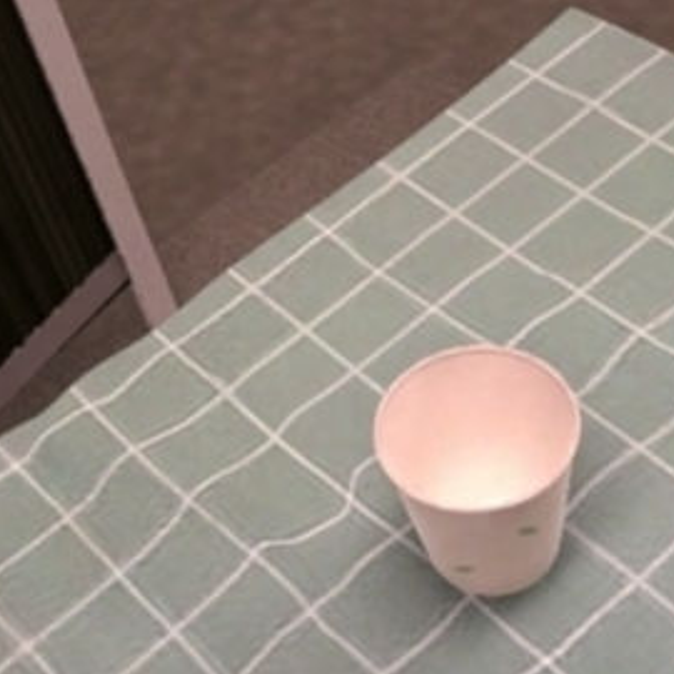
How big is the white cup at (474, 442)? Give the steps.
Actual size ~ 9.2 cm
Edges: (448, 581), (492, 347)
Size in the image = sqrt((492 - 448)**2 + (581 - 347)**2) = 238 px
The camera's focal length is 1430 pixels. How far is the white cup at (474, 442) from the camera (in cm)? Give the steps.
Depth = focal length * actual size / size in the image = 1430 * 9.2 / 238 = 55.3 cm
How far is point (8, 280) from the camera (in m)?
1.444
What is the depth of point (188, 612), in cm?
57.4
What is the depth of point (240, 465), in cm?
61.5
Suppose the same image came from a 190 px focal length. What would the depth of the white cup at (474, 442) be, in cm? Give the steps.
Depth = focal length * actual size / size in the image = 190 * 9.2 / 238 = 7.3 cm
